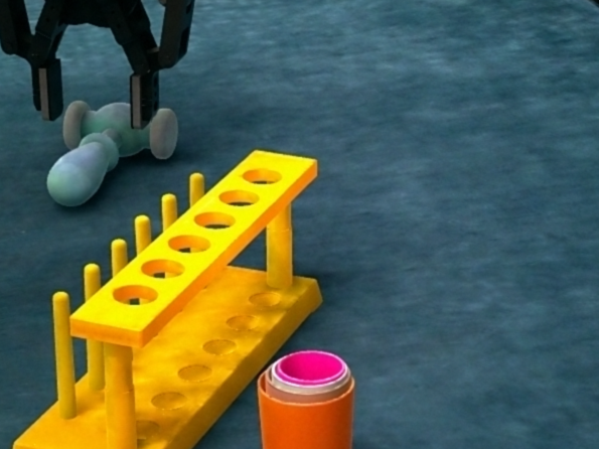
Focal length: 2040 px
<question>What is the direct line distance between the light blue toy hammer near (91, 139) and the peach cup near (343, 389), in millimetres? Digits only.</question>
<answer>442</answer>
<question>depth of the light blue toy hammer near (91, 139)
In millimetres, please. Digits only.</question>
<answer>1343</answer>
<question>is the white cup near (314, 390) closer than 700 mm to the camera</question>
<answer>no</answer>
<question>What depth does the camera see the peach cup near (343, 389) at, in millimetres? Digits only.</question>
<answer>952</answer>
<question>Estimate depth: the spot at (278, 408). In millimetres, please. Digits only.</question>
<answer>946</answer>
<question>what depth is the pink cup near (289, 367) at
In millimetres, please. Digits only.</question>
<answer>971</answer>
<question>As seen in the photo, which lies farther from the camera: the yellow test tube rack near (152, 424) or the spot at (596, 180)?</question>
<answer>spot at (596, 180)</answer>
